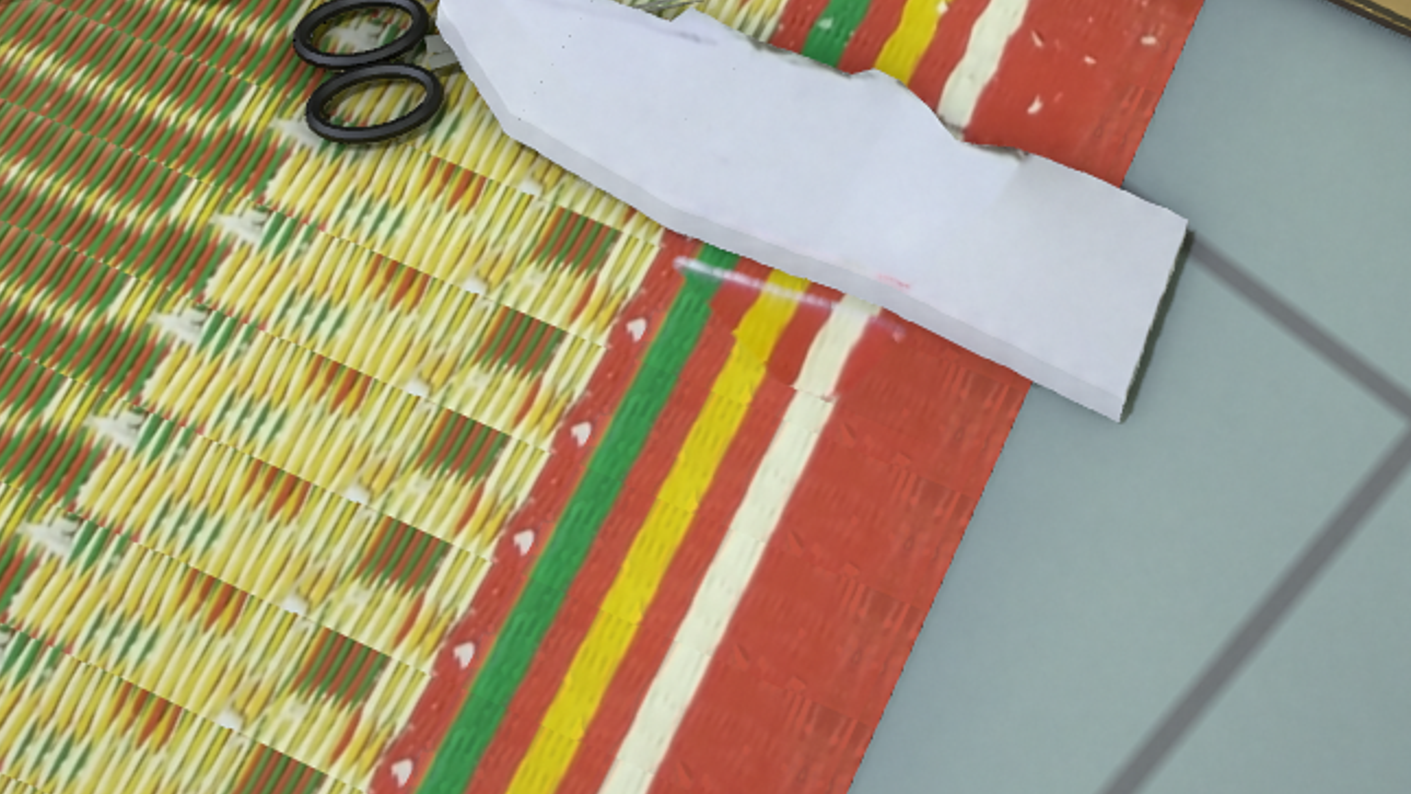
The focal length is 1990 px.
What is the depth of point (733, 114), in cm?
63.5
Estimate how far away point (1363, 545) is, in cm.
58.9
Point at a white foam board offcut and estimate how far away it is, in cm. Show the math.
Location: (884, 187)
Endpoints: (440, 5), (1158, 314)
Span in pixels = sqrt((1158 - 440)**2 + (314 - 5)**2) = 782 px
Actual span ~ 25.1 cm
Distance = focal length * actual span / span in pixels = 1990 * 25.1 / 782 = 63.9 cm
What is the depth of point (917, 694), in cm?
57.7
